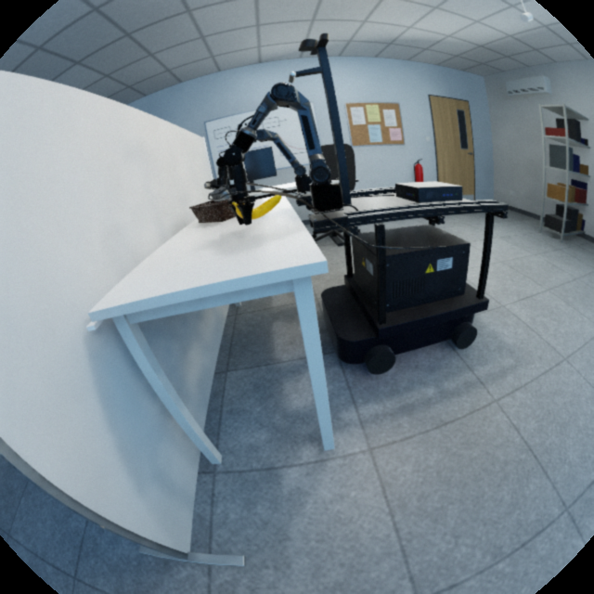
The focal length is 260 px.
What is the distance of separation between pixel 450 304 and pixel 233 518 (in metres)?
1.281

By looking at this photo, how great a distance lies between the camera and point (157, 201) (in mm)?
983

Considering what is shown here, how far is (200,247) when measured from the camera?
0.752m

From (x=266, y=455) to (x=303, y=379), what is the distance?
0.432 metres

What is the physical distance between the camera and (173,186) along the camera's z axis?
3.867ft

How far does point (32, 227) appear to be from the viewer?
0.328 meters

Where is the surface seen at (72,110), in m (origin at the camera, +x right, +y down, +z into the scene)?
(-0.619, -0.514, 0.399)

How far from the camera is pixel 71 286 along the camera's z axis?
1.487ft

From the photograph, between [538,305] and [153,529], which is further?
[538,305]

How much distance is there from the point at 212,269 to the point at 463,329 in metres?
1.176

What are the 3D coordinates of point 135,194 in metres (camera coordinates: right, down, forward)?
(-0.600, -0.380, 0.792)

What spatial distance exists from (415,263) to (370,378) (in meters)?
0.561

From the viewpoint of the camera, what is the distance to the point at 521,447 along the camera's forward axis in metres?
0.618

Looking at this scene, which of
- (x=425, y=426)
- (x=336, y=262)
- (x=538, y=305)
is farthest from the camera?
(x=336, y=262)

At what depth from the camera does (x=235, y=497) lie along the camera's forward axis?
0.728 metres

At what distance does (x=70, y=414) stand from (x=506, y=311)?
6.829ft

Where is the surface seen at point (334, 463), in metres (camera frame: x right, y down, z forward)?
(0.136, 0.602, 0.810)

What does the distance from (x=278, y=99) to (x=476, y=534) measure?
1.449m

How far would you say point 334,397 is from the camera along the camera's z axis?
1092mm

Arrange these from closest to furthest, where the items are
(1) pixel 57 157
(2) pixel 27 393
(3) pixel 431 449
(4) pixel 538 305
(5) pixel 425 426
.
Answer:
(2) pixel 27 393 → (1) pixel 57 157 → (3) pixel 431 449 → (5) pixel 425 426 → (4) pixel 538 305

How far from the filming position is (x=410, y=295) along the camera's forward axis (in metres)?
1.128

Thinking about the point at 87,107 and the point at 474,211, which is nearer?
the point at 87,107

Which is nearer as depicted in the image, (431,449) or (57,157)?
(57,157)
